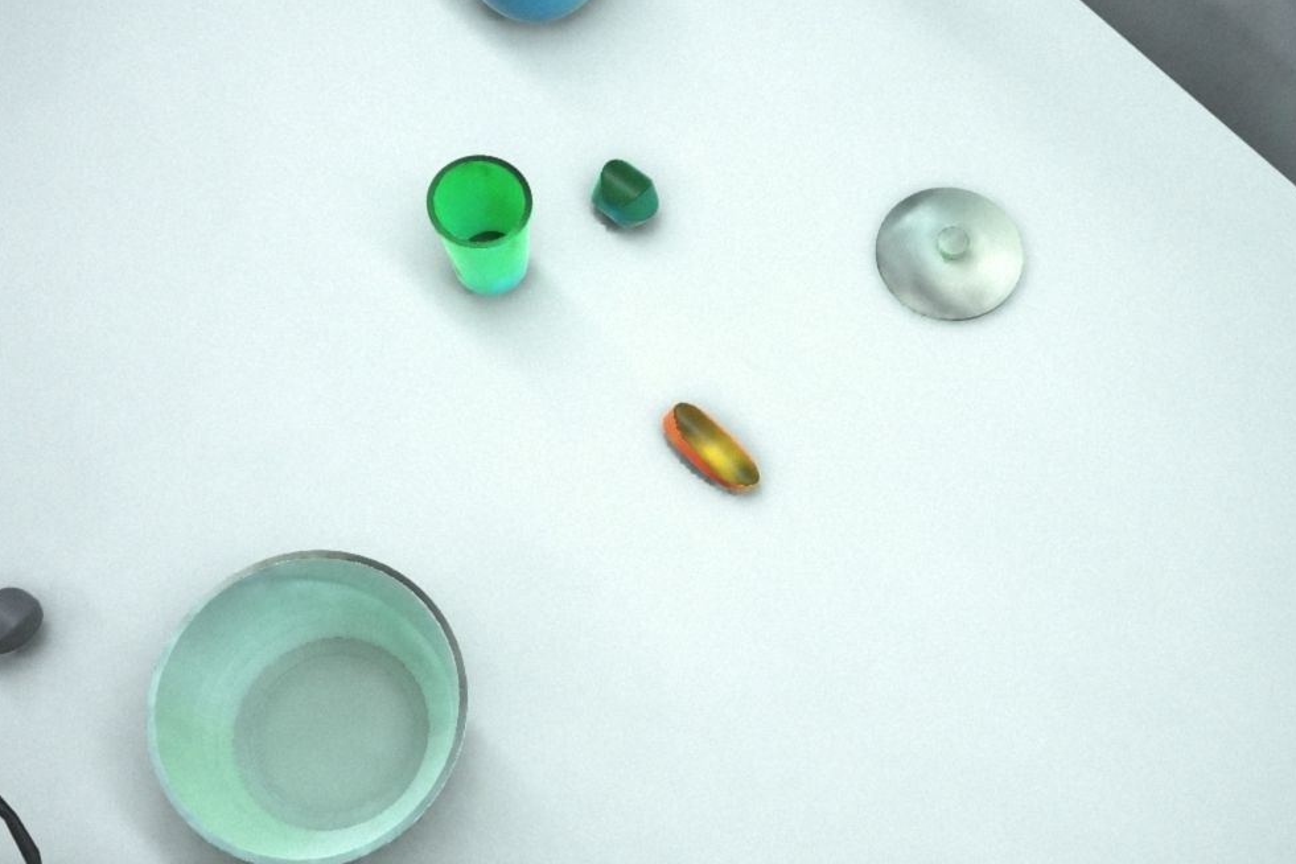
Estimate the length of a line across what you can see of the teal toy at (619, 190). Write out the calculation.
Real size ≈ 4.2 cm
Edge pixels: (598, 175), (654, 215)
Size in the image = sqrt((654 - 598)^2 + (215 - 175)^2) = 69 px
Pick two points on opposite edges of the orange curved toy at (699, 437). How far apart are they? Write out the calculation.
Real size ≈ 6.6 cm
Edge pixels: (670, 410), (754, 487)
Size in the image = sqrt((754 - 670)^2 + (487 - 410)^2) = 114 px
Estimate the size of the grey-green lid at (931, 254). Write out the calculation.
Real size ≈ 9.1 cm
Edge pixels: (875, 254), (1023, 254)
Size in the image = 1023 - 875 = 148 px
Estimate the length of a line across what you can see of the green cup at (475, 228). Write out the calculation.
Real size ≈ 5.7 cm
Edge pixels: (444, 244), (532, 200)
Size in the image = sqrt((532 - 444)^2 + (244 - 200)^2) = 98 px
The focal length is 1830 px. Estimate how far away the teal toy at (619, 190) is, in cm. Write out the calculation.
Depth = focal length * real size / size in the image = 1830 * 4.2 / 69 = 111.4 cm
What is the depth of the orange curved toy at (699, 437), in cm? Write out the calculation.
Depth = focal length * real size / size in the image = 1830 * 6.6 / 114 = 105.9 cm
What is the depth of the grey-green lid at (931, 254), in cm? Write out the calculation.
Depth = focal length * real size / size in the image = 1830 * 9.1 / 148 = 112.5 cm
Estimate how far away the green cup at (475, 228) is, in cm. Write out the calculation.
Depth = focal length * real size / size in the image = 1830 * 5.7 / 98 = 106.4 cm
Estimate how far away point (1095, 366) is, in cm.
110.2
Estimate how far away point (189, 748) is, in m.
0.96
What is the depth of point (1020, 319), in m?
1.11
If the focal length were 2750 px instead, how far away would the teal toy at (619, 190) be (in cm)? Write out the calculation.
Depth = focal length * real size / size in the image = 2750 * 4.2 / 69 = 167.4 cm
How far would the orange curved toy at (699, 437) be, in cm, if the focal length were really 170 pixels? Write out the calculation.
Depth = focal length * real size / size in the image = 170 * 6.6 / 114 = 9.8 cm
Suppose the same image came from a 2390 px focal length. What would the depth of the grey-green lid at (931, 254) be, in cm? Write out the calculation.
Depth = focal length * real size / size in the image = 2390 * 9.1 / 148 = 147.0 cm
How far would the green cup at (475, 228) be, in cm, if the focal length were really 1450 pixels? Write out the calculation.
Depth = focal length * real size / size in the image = 1450 * 5.7 / 98 = 84.3 cm
